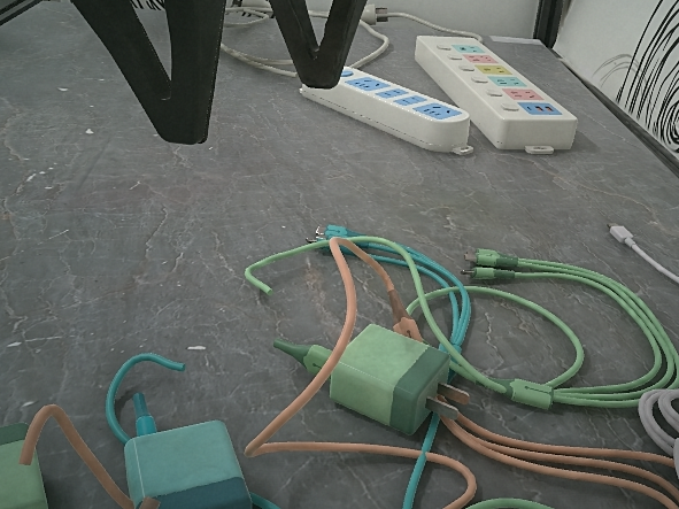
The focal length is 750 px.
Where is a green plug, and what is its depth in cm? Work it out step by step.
Position in the image: (382, 384)
Endpoints: (382, 423), (419, 342)
Size in the image = sqrt((419 - 382)^2 + (423 - 342)^2) = 89 px
True size ≈ 4.3 cm
Depth = focal length * true size / size in the image = 750 * 4.3 / 89 = 36.2 cm
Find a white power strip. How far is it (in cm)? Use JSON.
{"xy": [506, 124], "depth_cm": 67.1}
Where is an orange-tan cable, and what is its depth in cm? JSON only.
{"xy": [408, 326], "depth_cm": 37.9}
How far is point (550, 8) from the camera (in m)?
1.133
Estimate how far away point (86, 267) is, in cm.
44.6
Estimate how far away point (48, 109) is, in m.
0.666
